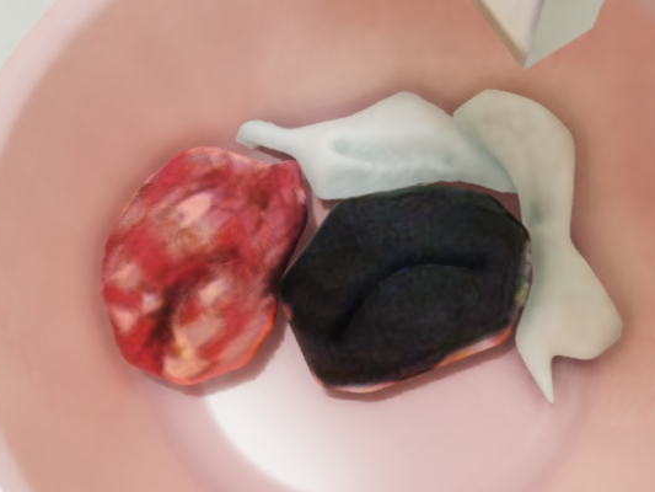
range the black cloth near 393,316 to the beige cloth near 578,301: 3.1 inches
distance camera to the black cloth near 393,316: 19.2 inches
sensor-to-surface at 590,149 distance: 20.1 inches
straight-line distance the red mottled cloth near 175,319 to the surface at 447,326: 4.4 inches
the beige cloth near 578,301 depth estimate: 19.5 inches
depth at the red mottled cloth near 175,319: 19.3 inches
